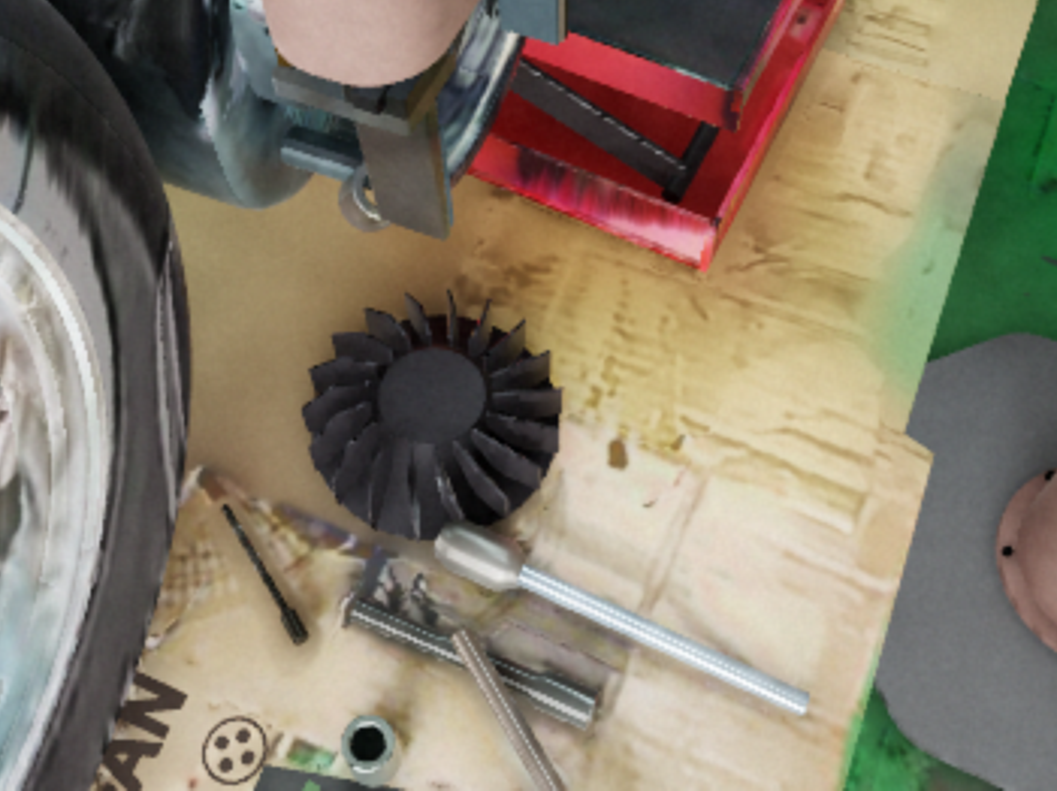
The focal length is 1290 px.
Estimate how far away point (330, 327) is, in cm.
68.3
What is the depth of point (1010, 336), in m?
1.402
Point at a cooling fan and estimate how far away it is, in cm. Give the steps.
Pixel: (427, 406)
Endpoints: (311, 441), (556, 386)
Span in pixels = √((556 − 311)² + (441 − 386)²) = 251 px
Actual span ≈ 12.7 cm
Distance from the camera = focal length × actual span ÷ span in pixels = 1290 × 12.7 ÷ 251 = 65.3 cm
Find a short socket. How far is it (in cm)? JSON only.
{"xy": [369, 768], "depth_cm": 52.8}
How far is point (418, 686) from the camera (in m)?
0.574
